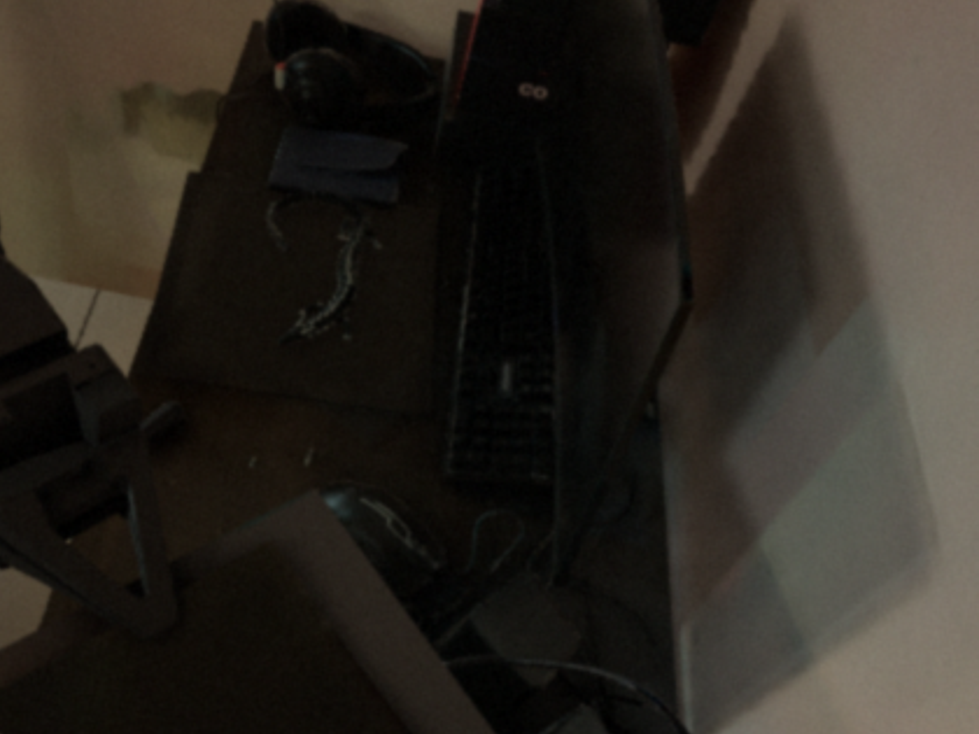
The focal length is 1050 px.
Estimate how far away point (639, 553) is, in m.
0.95
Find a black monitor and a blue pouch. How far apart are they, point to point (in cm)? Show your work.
Black monitor: pixel (618, 150), depth ≈ 78.4 cm
Blue pouch: pixel (346, 166), depth ≈ 117.0 cm
Offset in the image plane ≈ 22.8 cm
Depth offset = 117.0 - 78.4 = 38.6 cm
Total distance = √(offset in the image plane² + depth offset²) = √(22.8² + 38.6²) = 44.8 cm
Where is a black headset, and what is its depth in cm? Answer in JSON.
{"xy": [308, 24], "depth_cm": 126.4}
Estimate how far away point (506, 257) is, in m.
1.12
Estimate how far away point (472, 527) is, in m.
0.94
